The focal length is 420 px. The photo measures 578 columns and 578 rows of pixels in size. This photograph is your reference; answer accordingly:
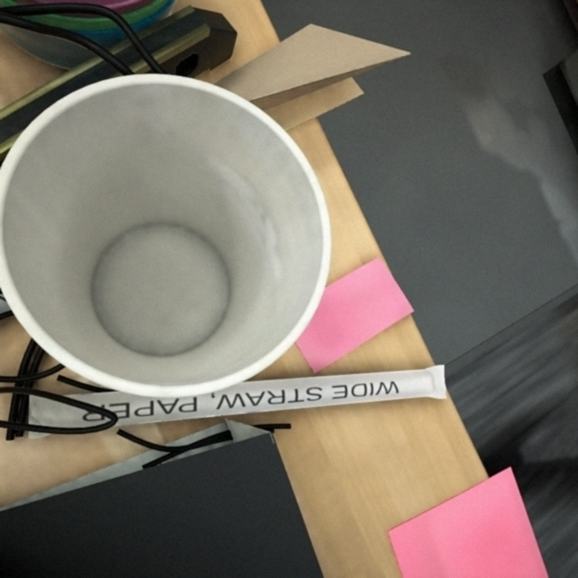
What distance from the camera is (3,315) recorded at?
201 mm

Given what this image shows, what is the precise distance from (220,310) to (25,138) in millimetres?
143

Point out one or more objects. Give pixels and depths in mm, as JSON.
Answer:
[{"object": "pink sticky note", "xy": [382, 299], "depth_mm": 277}, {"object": "thin cable", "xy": [56, 369], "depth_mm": 203}, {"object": "large white cup", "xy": [190, 296], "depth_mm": 241}, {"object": "black cable", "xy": [84, 41], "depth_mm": 147}]

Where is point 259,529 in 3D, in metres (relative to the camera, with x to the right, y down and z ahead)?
(-0.013, 0.103, 0.182)

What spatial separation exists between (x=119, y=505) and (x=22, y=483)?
2.30 inches

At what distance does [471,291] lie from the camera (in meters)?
1.57

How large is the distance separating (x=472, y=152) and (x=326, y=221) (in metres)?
1.75

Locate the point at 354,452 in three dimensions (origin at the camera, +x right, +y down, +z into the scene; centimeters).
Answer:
(4.1, 10.1, 26.1)

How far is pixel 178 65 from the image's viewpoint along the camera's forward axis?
250 millimetres

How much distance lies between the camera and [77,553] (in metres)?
0.19

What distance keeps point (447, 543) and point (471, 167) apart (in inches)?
64.48

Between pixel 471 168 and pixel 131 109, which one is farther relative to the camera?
pixel 471 168

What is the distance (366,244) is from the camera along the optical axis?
28.6 centimetres

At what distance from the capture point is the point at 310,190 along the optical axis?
0.15 meters

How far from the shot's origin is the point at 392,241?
1.49 m

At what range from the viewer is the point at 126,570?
18.5 cm

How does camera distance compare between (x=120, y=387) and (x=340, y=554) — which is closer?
(x=120, y=387)

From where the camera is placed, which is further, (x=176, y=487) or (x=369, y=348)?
(x=369, y=348)
